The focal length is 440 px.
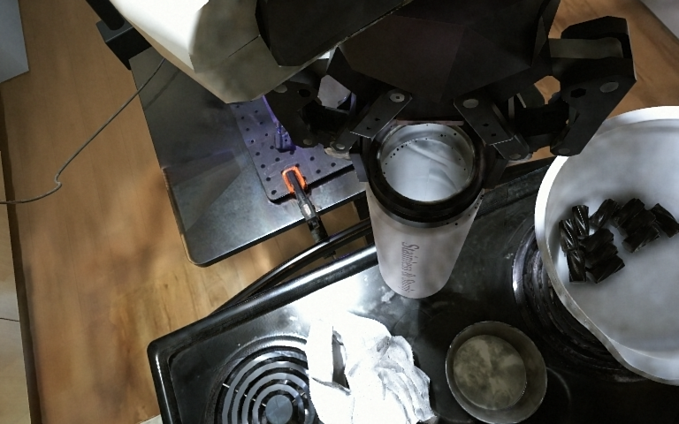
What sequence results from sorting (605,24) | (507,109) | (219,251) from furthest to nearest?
(219,251) → (507,109) → (605,24)

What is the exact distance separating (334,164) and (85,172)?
155.0 centimetres

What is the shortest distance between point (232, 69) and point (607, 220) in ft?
1.971

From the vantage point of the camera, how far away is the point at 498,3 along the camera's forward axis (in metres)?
0.106

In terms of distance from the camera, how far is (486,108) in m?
0.171

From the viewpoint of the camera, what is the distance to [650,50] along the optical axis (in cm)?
168.6

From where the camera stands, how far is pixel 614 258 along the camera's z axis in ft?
1.752

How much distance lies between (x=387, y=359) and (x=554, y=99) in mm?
367

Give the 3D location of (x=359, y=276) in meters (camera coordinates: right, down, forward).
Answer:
(0.027, 0.088, 0.606)

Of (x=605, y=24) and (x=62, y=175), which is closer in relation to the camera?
(x=605, y=24)

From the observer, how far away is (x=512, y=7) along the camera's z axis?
0.114 m

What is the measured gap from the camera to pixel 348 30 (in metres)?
0.074

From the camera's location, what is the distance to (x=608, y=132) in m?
0.481

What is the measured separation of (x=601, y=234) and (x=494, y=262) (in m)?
0.131

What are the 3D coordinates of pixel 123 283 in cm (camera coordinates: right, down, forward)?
(-79.5, 26.5, 162.9)

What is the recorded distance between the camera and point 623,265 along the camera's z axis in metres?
0.533

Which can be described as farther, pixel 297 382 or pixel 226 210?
pixel 226 210
